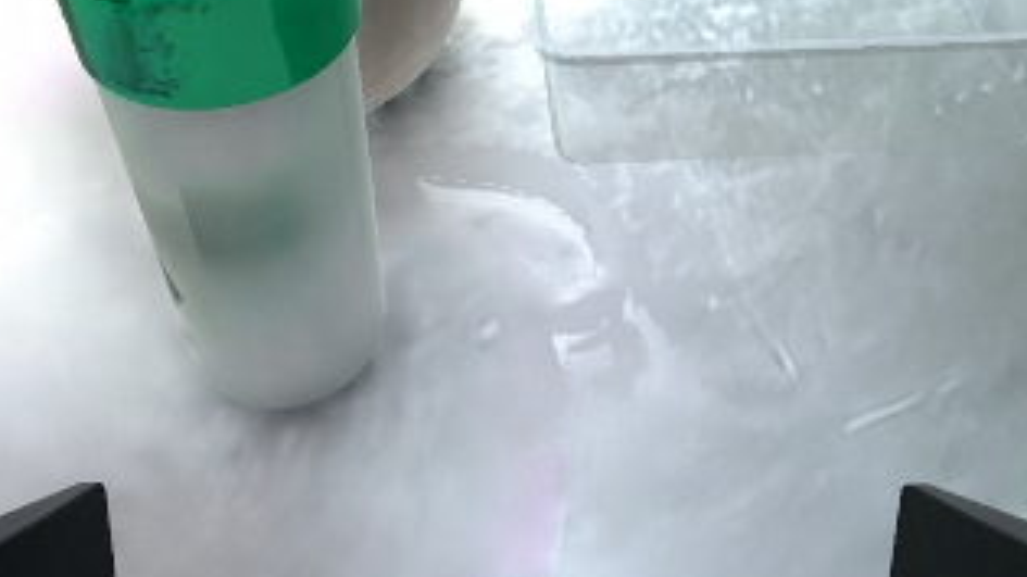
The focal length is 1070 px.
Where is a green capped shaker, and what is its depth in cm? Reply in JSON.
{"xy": [301, 171], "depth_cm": 24.4}
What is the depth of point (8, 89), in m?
0.41
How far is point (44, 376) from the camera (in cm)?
32.0
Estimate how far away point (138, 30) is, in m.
0.20
